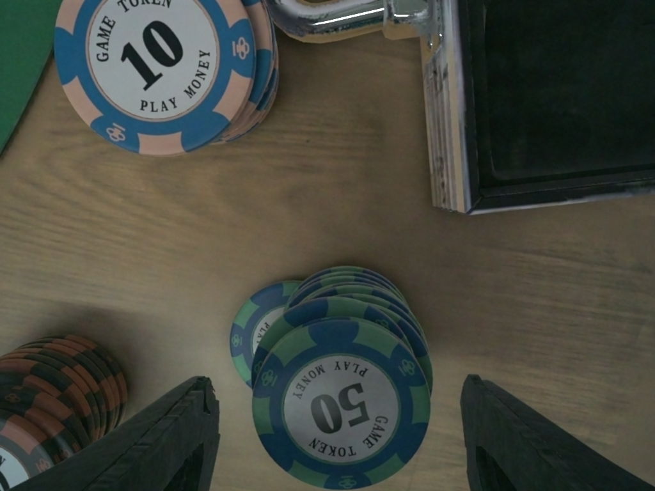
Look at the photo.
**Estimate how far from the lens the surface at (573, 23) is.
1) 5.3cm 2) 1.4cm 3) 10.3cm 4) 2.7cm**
3) 10.3cm

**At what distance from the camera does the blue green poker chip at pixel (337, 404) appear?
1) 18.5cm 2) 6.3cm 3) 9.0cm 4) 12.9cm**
3) 9.0cm

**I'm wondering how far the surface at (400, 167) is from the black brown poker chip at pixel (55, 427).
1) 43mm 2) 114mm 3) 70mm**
2) 114mm

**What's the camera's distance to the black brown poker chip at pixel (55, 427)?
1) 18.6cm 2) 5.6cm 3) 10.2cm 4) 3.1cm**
3) 10.2cm

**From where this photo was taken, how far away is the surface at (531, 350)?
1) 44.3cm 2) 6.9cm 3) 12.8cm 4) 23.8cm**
3) 12.8cm

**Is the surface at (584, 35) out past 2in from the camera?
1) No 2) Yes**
2) Yes

